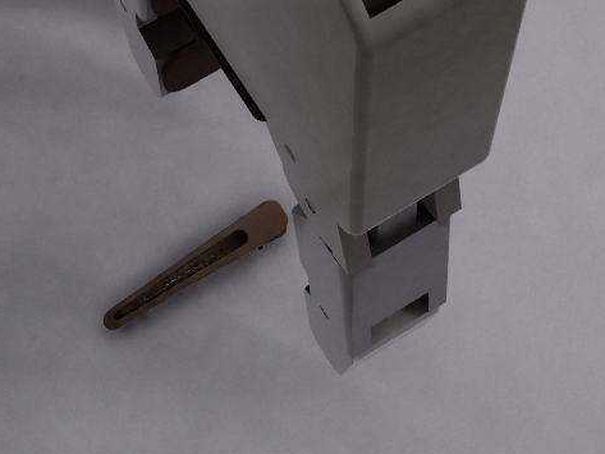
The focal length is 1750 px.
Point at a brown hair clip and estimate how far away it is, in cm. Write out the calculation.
Pixel: (270, 219)
Endpoints: (108, 328), (284, 211)
Size in pixels = √((284 − 108)² + (328 − 211)²) = 211 px
Actual size ≈ 8.0 cm
Depth = focal length × actual size / size in pixels = 1750 × 8.0 / 211 = 66.4 cm
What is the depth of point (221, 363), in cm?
66.2
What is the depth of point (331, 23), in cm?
32.3
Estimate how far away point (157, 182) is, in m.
0.672
